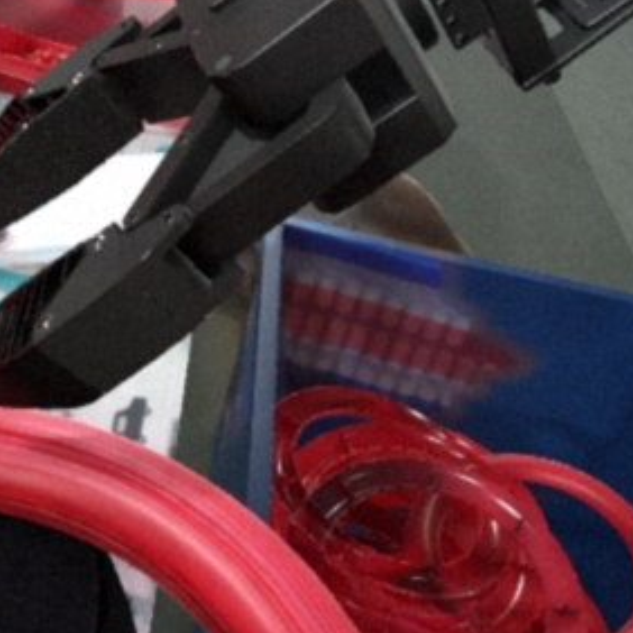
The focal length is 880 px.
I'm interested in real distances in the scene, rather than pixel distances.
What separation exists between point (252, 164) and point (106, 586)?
0.168 m

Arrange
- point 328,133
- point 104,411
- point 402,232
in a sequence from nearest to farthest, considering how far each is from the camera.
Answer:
point 328,133 → point 104,411 → point 402,232

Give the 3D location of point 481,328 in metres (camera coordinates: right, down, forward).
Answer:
(0.226, 0.018, 1.216)

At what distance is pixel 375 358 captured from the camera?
4.091ft

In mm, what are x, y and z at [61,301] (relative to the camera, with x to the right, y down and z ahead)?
(-64, -4, 222)

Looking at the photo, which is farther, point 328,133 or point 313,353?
point 313,353

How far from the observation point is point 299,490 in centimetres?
91.4

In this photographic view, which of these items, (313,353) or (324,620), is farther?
(313,353)

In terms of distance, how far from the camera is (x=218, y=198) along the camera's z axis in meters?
0.218

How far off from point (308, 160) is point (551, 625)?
76.9 centimetres

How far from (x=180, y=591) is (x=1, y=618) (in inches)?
2.30

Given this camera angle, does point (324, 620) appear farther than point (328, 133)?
Yes

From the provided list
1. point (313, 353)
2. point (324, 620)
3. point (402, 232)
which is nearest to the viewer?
point (324, 620)

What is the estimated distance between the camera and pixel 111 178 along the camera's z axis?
48.1 cm

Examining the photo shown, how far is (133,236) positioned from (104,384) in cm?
4.2

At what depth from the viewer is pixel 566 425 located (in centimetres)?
133.9

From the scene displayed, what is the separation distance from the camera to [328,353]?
1241 millimetres

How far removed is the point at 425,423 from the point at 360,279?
0.205m

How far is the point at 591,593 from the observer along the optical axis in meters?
1.324

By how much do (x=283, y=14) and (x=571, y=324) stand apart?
1.065 metres

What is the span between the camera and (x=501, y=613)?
36.44 inches

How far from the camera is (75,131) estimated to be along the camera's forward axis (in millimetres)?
295

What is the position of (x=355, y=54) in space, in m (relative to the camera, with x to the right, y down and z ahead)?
(0.009, -0.062, 0.215)
